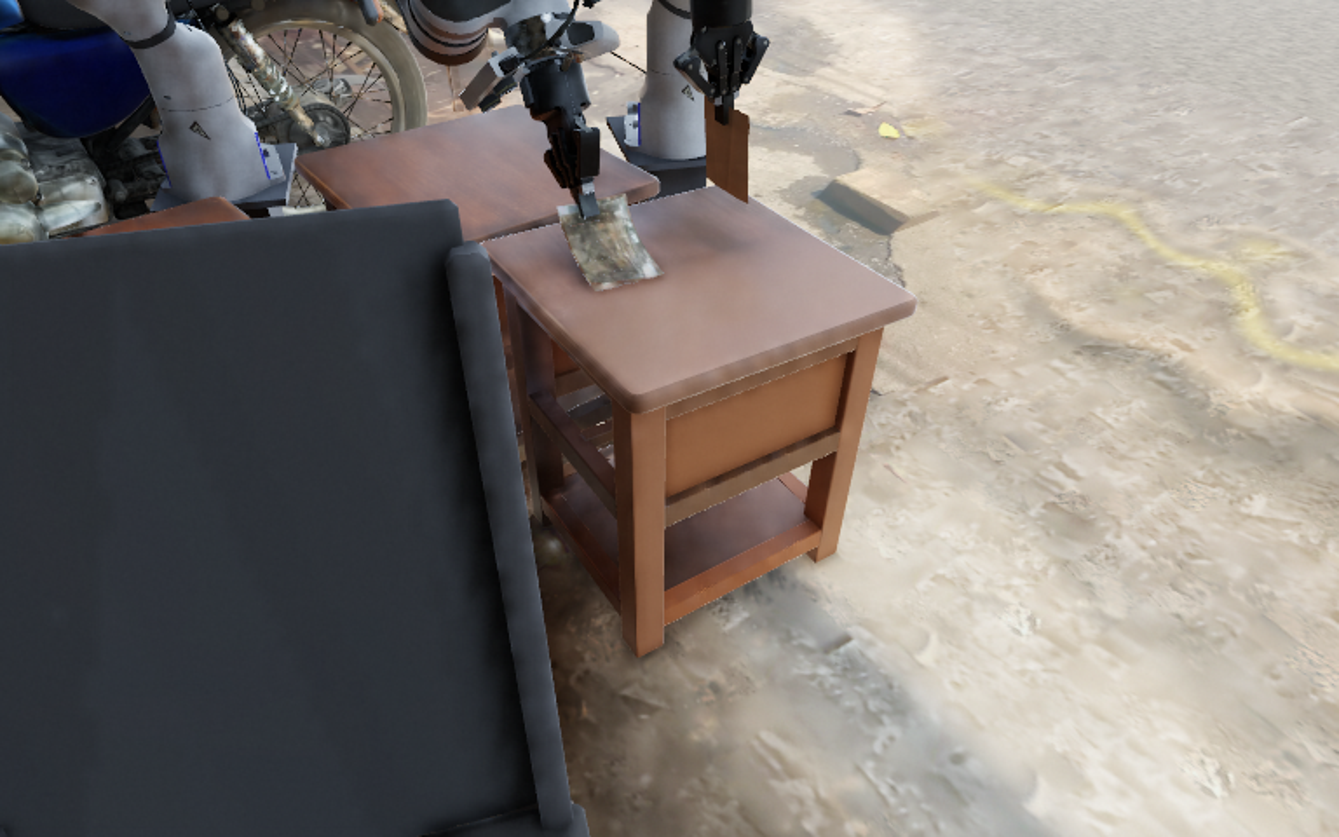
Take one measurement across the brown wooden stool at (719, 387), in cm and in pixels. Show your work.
True size ~ 55.5 cm
Endpoints: (673, 195), (765, 573)
Size in pixels = sqrt((765 - 673)**2 + (573 - 195)**2) = 389 px
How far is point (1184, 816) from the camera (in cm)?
101.6
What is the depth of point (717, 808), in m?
1.01
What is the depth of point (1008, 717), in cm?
111.3
